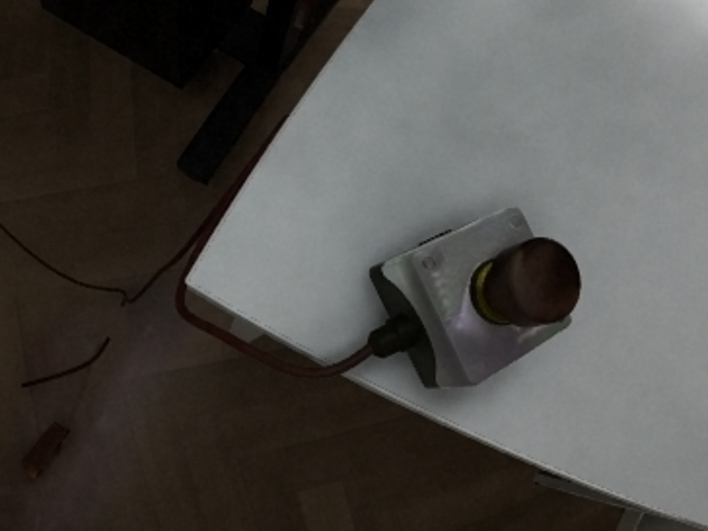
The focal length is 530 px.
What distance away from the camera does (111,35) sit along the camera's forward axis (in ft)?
2.823

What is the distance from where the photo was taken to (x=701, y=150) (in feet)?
1.346

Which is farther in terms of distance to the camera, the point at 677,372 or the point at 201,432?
the point at 201,432

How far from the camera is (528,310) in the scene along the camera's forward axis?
0.218 meters

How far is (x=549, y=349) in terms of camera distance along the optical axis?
0.331 meters

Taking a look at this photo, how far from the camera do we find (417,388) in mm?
305

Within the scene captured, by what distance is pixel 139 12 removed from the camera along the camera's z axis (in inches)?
29.33

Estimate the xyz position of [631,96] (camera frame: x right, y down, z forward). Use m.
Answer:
(0.234, -0.143, 0.396)

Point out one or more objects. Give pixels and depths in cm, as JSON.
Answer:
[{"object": "stop button", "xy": [493, 312], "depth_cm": 25.3}]

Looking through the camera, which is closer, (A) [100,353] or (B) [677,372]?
(B) [677,372]

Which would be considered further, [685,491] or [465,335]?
[685,491]

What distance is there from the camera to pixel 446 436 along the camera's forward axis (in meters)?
1.053

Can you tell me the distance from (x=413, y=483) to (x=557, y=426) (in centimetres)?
77.2

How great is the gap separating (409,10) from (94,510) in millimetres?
973

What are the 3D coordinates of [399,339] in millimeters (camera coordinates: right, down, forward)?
(24, 39, 279)

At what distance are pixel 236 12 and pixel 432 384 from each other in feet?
2.953

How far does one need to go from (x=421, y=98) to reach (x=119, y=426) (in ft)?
2.767

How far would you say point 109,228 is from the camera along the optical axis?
37.57 inches
